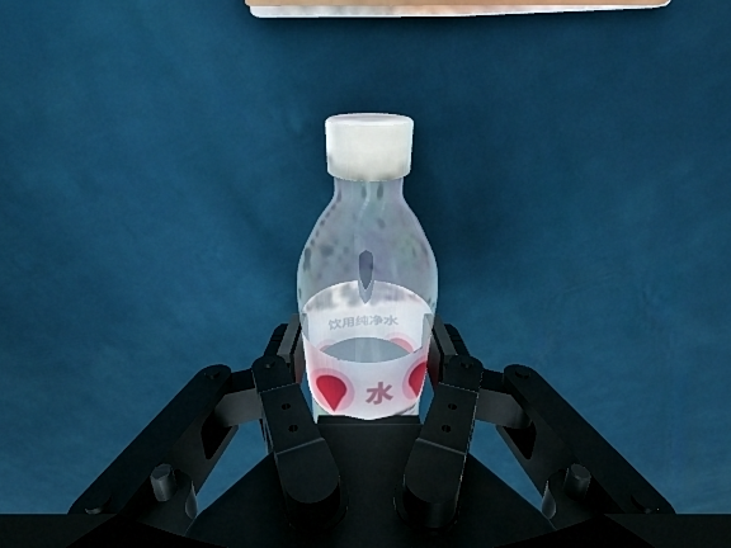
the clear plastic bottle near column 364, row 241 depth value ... 0.13 meters
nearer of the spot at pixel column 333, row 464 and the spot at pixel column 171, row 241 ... the spot at pixel column 333, row 464
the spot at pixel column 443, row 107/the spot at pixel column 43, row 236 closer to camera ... the spot at pixel column 443, row 107
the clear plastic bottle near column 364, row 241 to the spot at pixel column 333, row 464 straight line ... 0.07 meters
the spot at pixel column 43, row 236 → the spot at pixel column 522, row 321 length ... 0.26 meters
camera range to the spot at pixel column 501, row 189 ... 0.17 meters
